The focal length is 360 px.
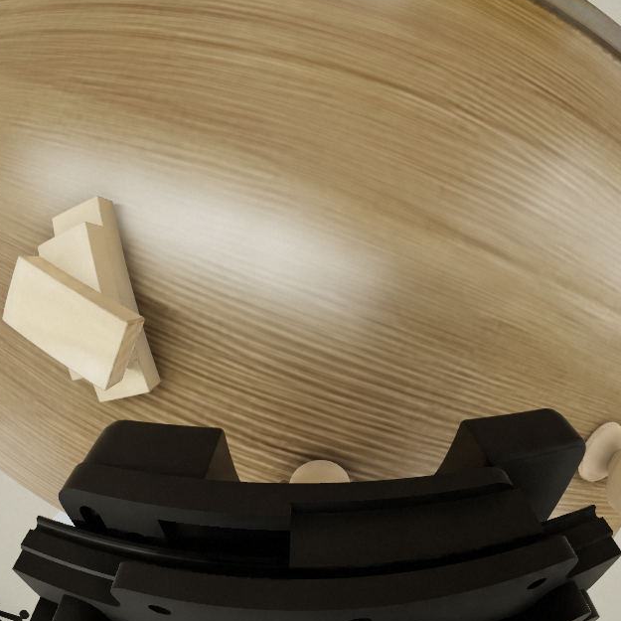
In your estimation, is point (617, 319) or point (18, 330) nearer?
point (18, 330)

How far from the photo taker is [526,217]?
155mm

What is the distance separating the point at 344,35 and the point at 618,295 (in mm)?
211

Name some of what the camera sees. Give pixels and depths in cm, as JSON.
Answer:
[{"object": "wooden egg cup", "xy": [607, 438], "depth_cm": 15.8}, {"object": "wooden block", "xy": [72, 339], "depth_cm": 11.6}]

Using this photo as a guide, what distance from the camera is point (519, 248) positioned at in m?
0.16

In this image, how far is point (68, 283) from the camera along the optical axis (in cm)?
11.7

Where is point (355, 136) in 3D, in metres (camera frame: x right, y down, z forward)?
(0.020, -0.079, 0.152)

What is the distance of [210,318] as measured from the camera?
0.524ft

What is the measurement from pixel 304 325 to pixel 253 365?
0.03 m

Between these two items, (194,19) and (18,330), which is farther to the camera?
(194,19)

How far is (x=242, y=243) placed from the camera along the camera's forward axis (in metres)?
0.16

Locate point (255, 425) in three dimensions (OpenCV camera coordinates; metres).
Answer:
(-0.026, 0.054, 0.165)

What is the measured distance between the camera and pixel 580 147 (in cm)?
15.1

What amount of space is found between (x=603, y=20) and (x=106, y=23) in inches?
13.24

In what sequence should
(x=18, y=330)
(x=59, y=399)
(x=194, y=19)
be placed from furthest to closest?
(x=59, y=399)
(x=194, y=19)
(x=18, y=330)

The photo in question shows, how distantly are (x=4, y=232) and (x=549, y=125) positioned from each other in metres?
0.31

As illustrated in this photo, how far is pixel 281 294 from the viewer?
159 millimetres

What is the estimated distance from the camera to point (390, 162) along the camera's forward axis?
0.15m
